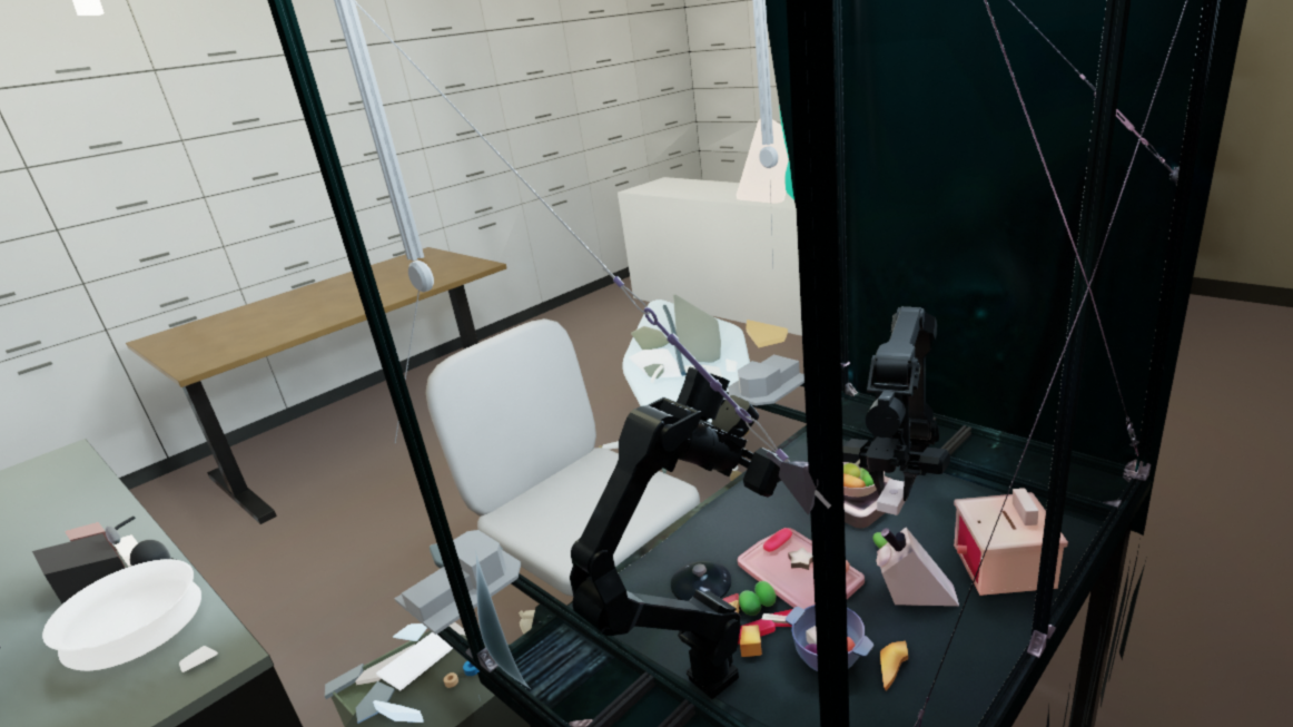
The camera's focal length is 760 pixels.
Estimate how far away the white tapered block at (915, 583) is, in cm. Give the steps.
True span ≈ 14.7 cm
Opposite edges: (884, 545), (933, 605)
Span in pixels = sqrt((933 - 884)^2 + (605 - 545)^2) = 77 px
Distance from the camera = focal length * true span / span in pixels = 760 * 14.7 / 77 = 145.1 cm
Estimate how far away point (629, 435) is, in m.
1.011
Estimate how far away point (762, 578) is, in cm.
146.8
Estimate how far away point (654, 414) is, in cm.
100.4
